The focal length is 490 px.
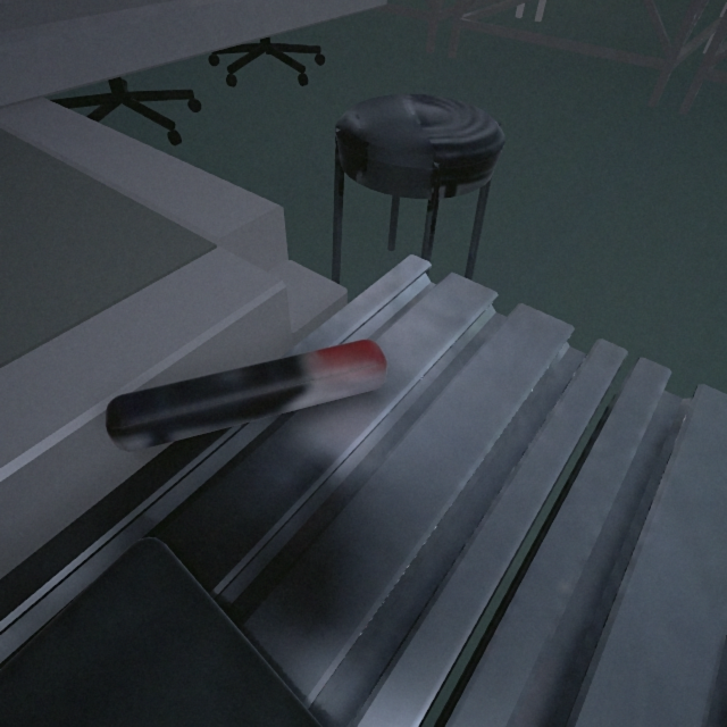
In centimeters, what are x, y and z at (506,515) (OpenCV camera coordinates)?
(3.6, 3.8, 12.3)

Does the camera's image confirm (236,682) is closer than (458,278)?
Yes

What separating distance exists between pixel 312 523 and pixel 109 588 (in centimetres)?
5.1

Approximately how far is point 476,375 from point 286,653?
0.094 meters

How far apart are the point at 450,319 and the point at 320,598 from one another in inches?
4.03

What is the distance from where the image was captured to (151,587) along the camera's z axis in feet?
0.300

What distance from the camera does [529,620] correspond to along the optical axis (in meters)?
0.106

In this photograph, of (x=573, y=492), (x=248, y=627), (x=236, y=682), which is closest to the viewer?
(x=236, y=682)

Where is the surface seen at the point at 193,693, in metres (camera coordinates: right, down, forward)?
(-0.028, 0.054, 0.080)

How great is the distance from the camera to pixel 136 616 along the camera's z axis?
0.088 meters

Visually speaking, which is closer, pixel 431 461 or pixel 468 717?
pixel 468 717

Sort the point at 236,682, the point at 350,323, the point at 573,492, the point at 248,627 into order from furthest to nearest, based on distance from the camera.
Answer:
the point at 350,323
the point at 573,492
the point at 248,627
the point at 236,682

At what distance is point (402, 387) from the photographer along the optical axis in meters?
0.151

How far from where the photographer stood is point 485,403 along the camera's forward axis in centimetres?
14.8

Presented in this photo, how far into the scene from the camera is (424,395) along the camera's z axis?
16.1 centimetres

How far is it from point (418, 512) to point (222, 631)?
54 mm

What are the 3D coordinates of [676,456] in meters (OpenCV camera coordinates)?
(0.088, 0.026, 0.137)

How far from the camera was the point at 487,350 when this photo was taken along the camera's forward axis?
164mm

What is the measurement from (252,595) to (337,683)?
0.090ft

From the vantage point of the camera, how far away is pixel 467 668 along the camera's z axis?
117 mm

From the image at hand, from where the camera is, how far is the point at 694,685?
99 mm

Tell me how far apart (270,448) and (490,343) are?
0.081 metres
